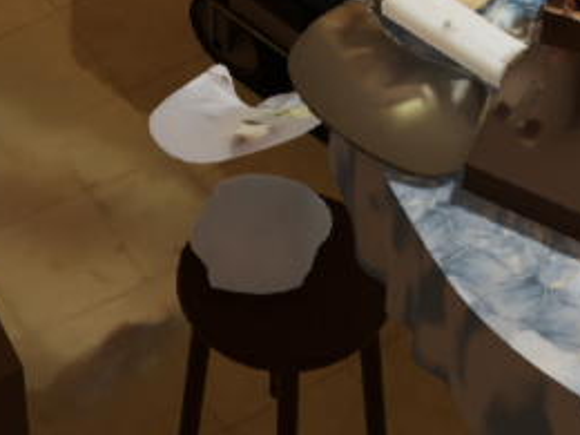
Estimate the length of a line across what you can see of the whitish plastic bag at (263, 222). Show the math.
Physical size: about 16.0 cm
Endpoints: (230, 289), (286, 178)
Size in pixels = sqrt((286 - 230)^2 + (289 - 178)^2) = 124 px
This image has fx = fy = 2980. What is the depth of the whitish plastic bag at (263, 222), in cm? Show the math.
Depth = focal length * physical size / size in pixels = 2980 * 16.0 / 124 = 384.5 cm
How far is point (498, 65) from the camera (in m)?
3.523
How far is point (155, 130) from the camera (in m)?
3.647
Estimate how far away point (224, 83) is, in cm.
370.8
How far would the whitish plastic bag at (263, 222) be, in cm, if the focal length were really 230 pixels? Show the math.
Depth = focal length * physical size / size in pixels = 230 * 16.0 / 124 = 29.7 cm
